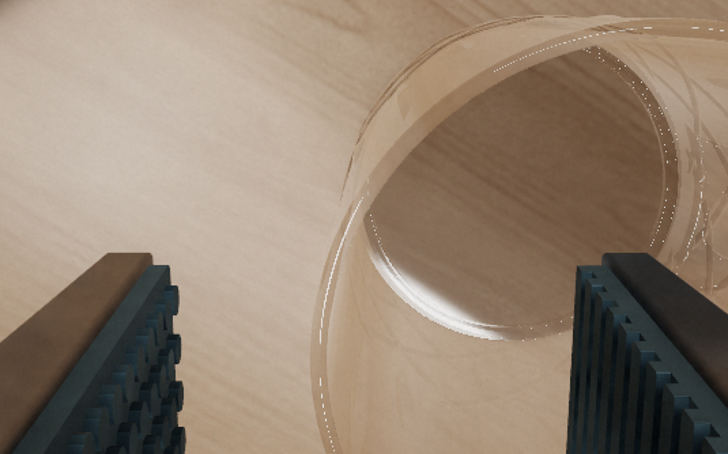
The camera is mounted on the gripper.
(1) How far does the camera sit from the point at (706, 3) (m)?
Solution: 0.200 meters
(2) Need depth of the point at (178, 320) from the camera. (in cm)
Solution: 21.6 centimeters
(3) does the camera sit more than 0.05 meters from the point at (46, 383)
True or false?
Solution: true
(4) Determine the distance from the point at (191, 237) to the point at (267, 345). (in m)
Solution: 0.029 meters
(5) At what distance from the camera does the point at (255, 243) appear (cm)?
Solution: 21.2 centimeters
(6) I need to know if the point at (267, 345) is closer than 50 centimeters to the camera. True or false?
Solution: true
